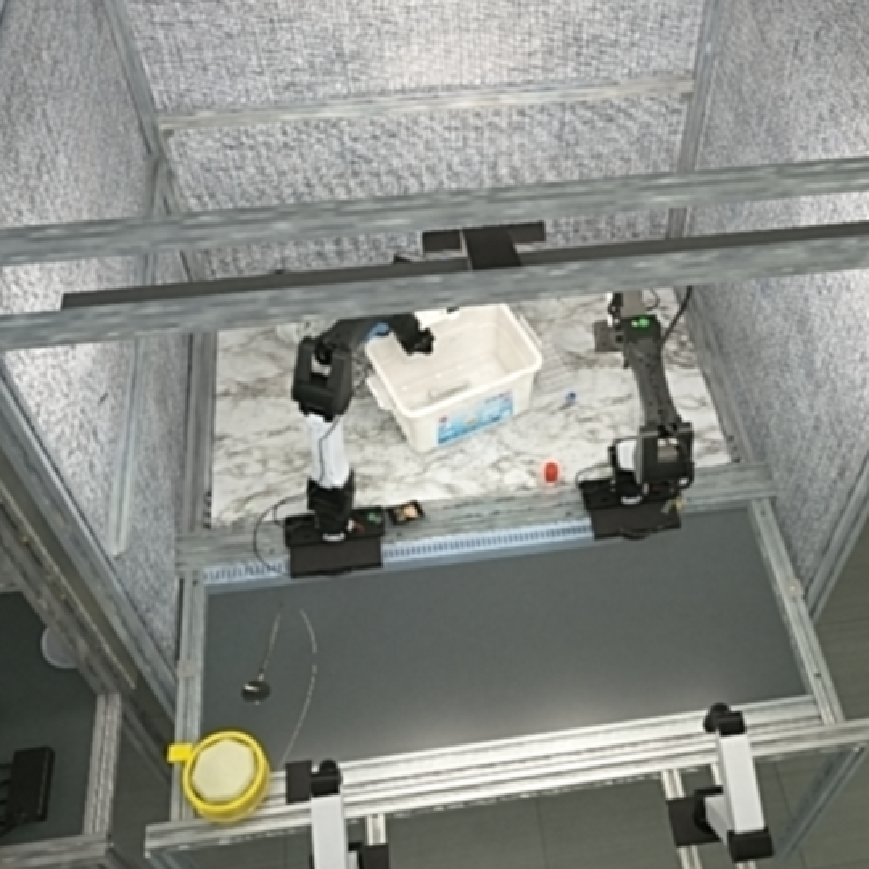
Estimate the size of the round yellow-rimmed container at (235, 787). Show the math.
Actual size ≈ 14.6 cm
Edges: (206, 738), (245, 817)
Size in pixels = √((245 − 206)² + (817 − 738)²) = 88 px
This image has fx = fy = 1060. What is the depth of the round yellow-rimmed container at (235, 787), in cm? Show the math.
Depth = focal length × actual size ÷ size in pixels = 1060 × 14.6 ÷ 88 = 175.9 cm
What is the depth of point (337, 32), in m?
2.182
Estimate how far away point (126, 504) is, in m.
1.725
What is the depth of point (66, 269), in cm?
164.2
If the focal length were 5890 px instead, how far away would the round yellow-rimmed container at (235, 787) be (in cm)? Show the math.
Depth = focal length × actual size ÷ size in pixels = 5890 × 14.6 ÷ 88 = 977.2 cm
